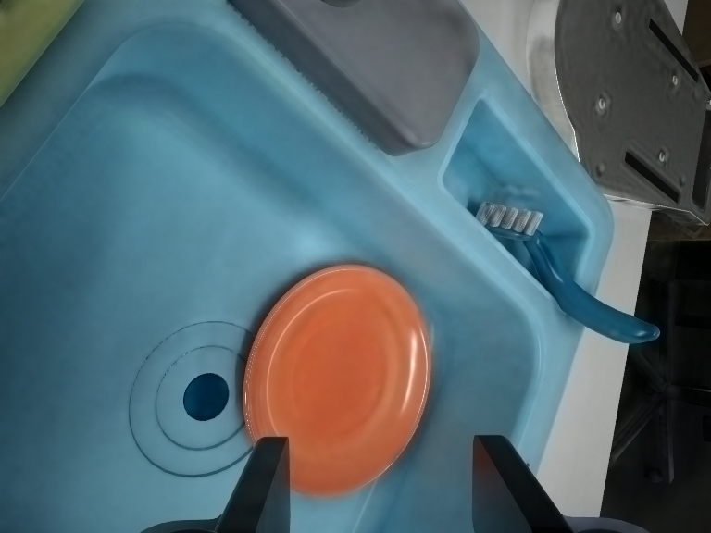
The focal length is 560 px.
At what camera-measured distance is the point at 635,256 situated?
18.77 inches

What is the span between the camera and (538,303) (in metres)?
0.236

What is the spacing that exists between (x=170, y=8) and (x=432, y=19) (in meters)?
0.079

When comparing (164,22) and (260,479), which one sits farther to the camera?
(164,22)

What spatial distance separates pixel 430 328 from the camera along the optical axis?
0.277 metres

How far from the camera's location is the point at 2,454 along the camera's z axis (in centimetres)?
16.8

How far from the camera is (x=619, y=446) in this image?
5.740ft

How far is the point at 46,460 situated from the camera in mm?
175

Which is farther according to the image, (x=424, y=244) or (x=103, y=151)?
(x=424, y=244)

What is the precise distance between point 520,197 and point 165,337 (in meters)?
0.167

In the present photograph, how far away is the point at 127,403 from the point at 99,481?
2.6 centimetres

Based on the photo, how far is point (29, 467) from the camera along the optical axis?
0.565 ft

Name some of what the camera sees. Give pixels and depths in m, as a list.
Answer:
- blue brush (526,219): 0.233 m
- orange round dish (333,324): 0.237 m
- chair (655,382): 1.812 m

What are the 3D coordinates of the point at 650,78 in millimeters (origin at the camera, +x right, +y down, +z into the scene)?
(233, -149, 438)

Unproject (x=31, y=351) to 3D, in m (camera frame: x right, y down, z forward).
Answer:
(-0.100, 0.026, 0.172)

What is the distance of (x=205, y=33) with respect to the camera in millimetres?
150
